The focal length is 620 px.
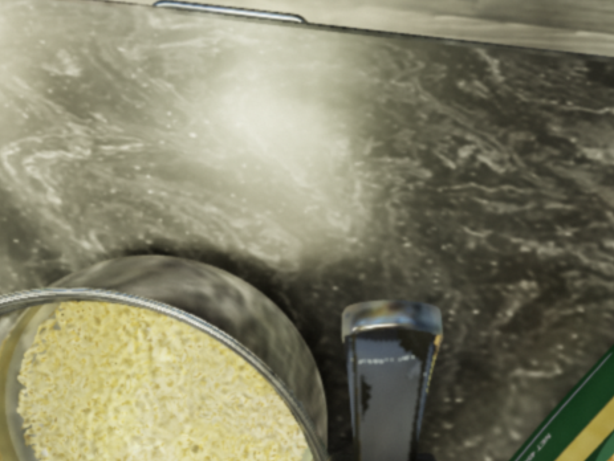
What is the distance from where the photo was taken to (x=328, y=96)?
285 millimetres

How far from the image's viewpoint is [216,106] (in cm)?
29.0

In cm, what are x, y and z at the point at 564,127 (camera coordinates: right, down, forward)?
(12.0, -4.7, 27.9)

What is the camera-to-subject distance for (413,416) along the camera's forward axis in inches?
4.52

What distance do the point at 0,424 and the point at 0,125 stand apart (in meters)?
0.142

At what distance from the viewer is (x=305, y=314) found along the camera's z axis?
30.7 centimetres

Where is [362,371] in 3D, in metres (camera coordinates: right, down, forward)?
(0.010, 0.024, 0.108)

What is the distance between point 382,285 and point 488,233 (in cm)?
5.6

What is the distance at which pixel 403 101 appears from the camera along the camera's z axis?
28.3 centimetres

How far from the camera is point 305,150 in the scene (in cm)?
29.1

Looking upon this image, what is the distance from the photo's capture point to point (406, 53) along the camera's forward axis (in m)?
0.278

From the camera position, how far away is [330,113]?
11.28 inches

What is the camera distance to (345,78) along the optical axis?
283 mm

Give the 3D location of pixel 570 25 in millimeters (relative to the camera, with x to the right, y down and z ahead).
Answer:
(475, -367, 1078)

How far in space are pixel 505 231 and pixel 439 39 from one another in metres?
0.095
